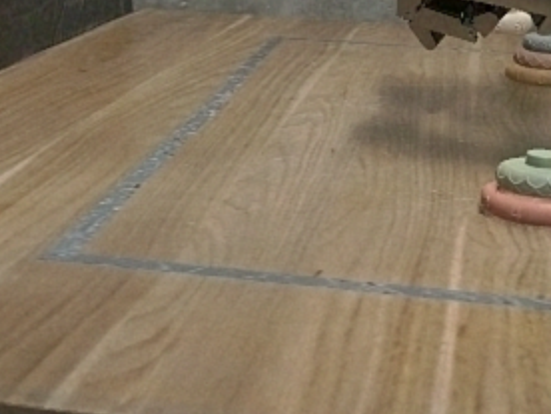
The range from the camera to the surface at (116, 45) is 169.9 centimeters.
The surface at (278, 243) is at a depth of 88.8 centimeters.
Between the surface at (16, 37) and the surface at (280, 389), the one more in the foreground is the surface at (280, 389).
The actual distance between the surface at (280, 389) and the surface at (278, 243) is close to 24.4 centimeters.
